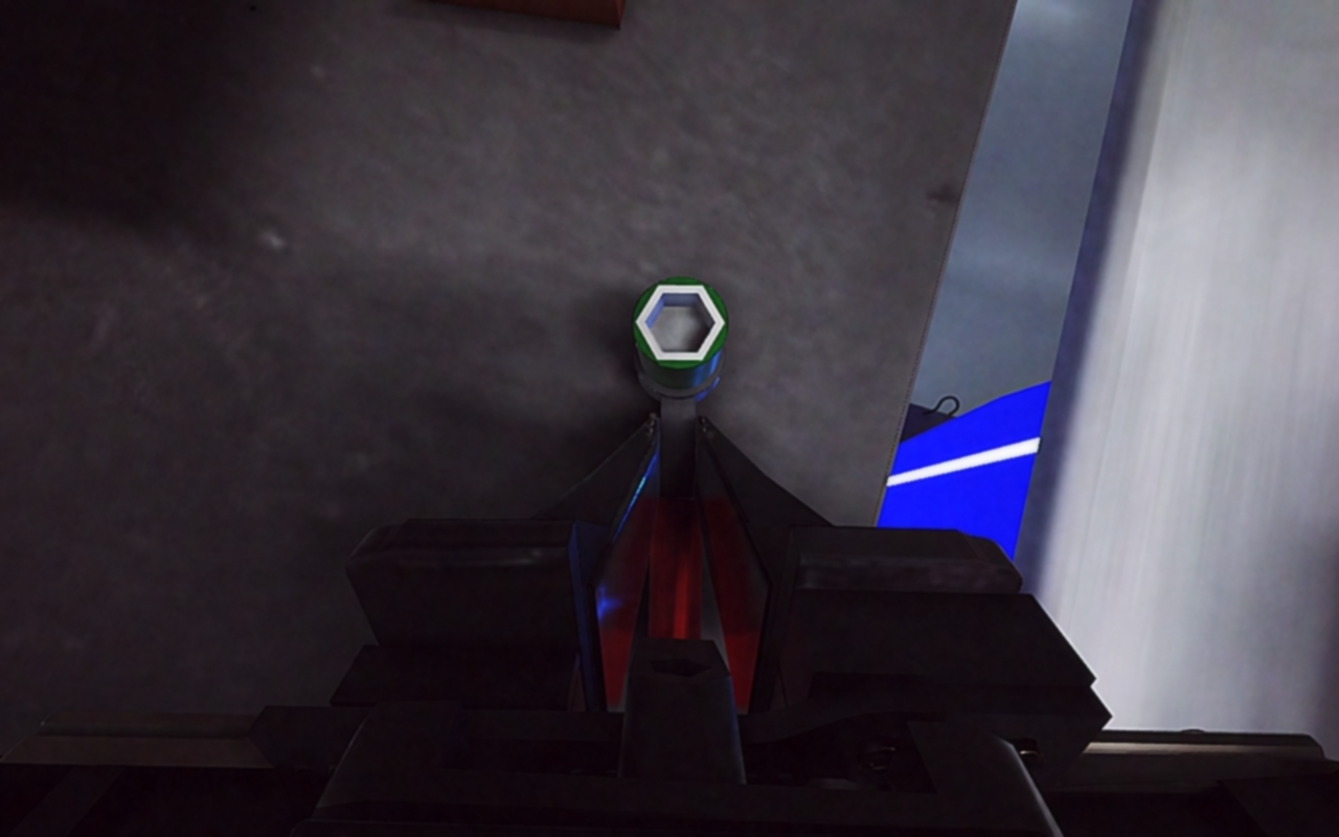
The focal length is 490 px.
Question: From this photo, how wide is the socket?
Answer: Around 0.021 metres

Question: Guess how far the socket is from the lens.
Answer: Around 0.119 metres

